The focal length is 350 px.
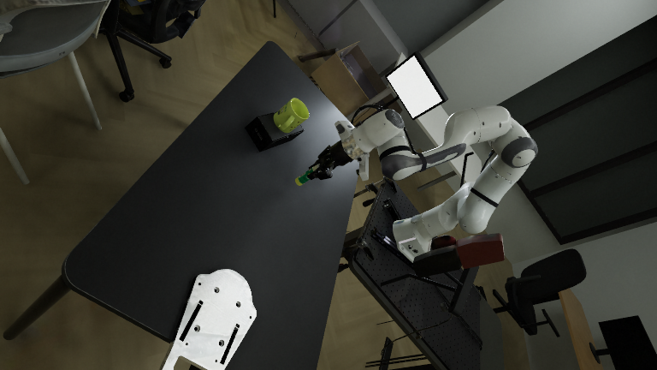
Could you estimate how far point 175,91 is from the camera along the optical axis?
6.669ft

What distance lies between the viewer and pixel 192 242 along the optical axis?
0.893 metres

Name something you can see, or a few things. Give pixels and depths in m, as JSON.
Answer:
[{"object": "silver metal plate", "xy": [210, 319], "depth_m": 0.823}, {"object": "yellow green mug", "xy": [284, 121], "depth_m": 1.204}]

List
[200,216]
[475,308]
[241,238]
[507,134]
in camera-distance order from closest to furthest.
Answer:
[200,216]
[241,238]
[507,134]
[475,308]

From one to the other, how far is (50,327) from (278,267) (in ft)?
2.747

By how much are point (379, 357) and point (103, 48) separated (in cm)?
242.0

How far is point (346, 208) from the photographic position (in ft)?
4.785

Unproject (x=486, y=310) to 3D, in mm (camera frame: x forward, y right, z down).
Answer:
(2003, 901, 715)

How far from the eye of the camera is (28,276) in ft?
3.963

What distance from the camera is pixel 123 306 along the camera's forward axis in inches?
28.41

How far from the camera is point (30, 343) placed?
114.0 cm

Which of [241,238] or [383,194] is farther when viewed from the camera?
[383,194]

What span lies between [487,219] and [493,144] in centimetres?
29.0

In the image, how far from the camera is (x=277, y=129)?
1.224 meters

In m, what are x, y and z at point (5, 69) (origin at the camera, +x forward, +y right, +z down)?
(1.010, -0.929, -0.331)

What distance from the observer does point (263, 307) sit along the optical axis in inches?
37.80

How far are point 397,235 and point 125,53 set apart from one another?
1.712 metres
